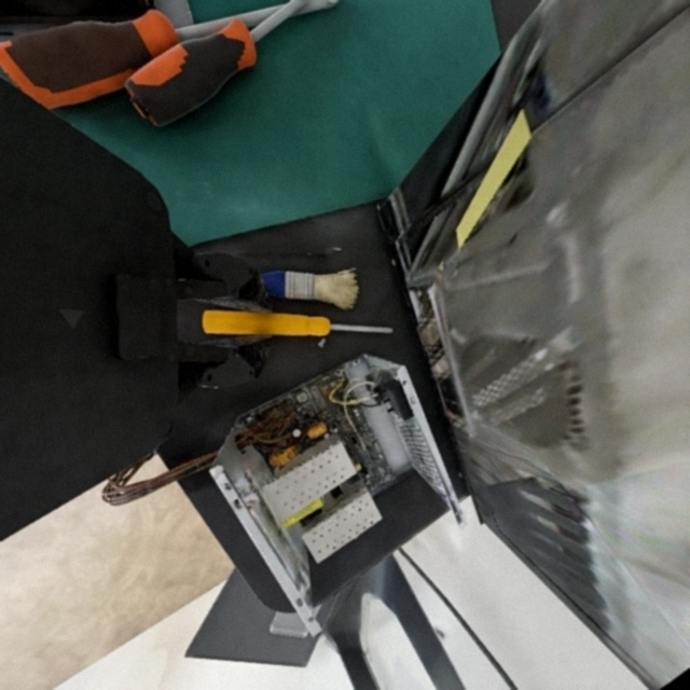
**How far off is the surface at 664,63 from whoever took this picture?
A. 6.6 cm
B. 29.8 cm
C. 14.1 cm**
A

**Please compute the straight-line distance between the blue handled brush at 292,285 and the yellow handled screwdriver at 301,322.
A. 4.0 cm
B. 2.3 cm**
A

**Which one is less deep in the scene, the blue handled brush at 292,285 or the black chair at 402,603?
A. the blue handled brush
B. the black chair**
A

